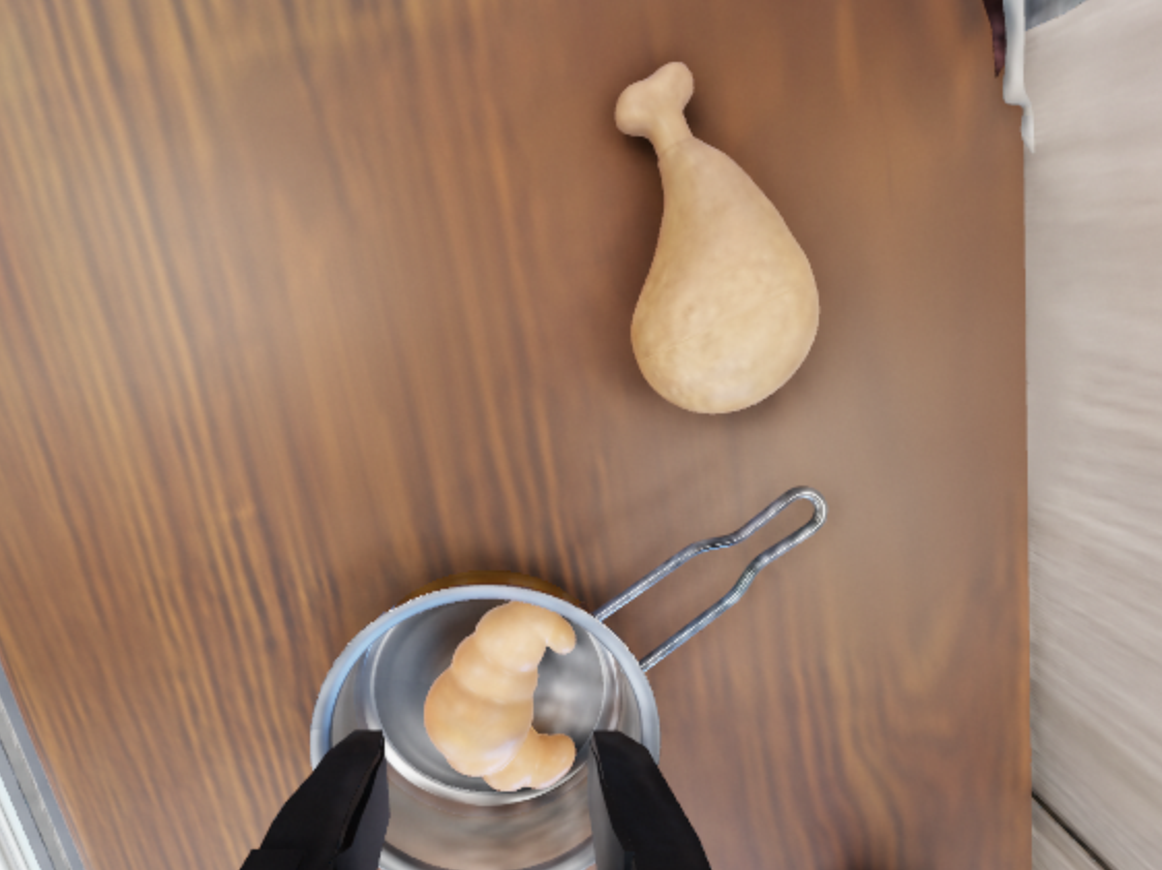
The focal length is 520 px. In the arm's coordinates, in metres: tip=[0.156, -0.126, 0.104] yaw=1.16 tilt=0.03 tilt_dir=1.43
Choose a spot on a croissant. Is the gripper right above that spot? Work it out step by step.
Croissant: pixel (478, 703)
Going straight down, the gripper lands at: (491, 732)
Error right in the image: about -0.004 m
Error up in the image: about 0.008 m
Image right, in the arm's axes = (cos(yaw), sin(yaw)) = (cos(1.16), sin(1.16)) = (0.399, 0.917)
Image up, in the arm's axes = (-sin(yaw), cos(yaw)) = (-0.917, 0.399)
Move = error right * image right + error up * image up = -0.004 * (0.399, 0.917) + 0.008 * (-0.917, 0.399) = (-0.009, 0.000) m
Goal = tip + move = (0.156, -0.126) + (-0.009, 0.000) = (0.147, -0.126) m
Length of the move = sqrt((-0.009)^2 + 0.000^2) = 0.009 m
Lined up (within 0.02 m)? 0.009 < 0.02, so yes
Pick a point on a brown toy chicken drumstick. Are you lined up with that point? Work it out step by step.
Brown toy chicken drumstick: pixel (714, 290)
Going straight down, the gripper lands at: (491, 732)
Error right in the image: about 0.054 m
Error up in the image: about 0.119 m
Image right, in the arm's axes = (cos(yaw), sin(yaw)) = (cos(1.16), sin(1.16)) = (0.399, 0.917)
Image up, in the arm's axes = (-sin(yaw), cos(yaw)) = (-0.917, 0.399)
Move = error right * image right + error up * image up = 0.054 * (0.399, 0.917) + 0.119 * (-0.917, 0.399) = (-0.088, 0.097) m
Goal = tip + move = (0.156, -0.126) + (-0.088, 0.097) = (0.068, -0.029) m
Length of the move = sqrt((-0.088)^2 + 0.097^2) = 0.131 m
Lined up (within 0.02 m)? 0.131 >= 0.02, so no
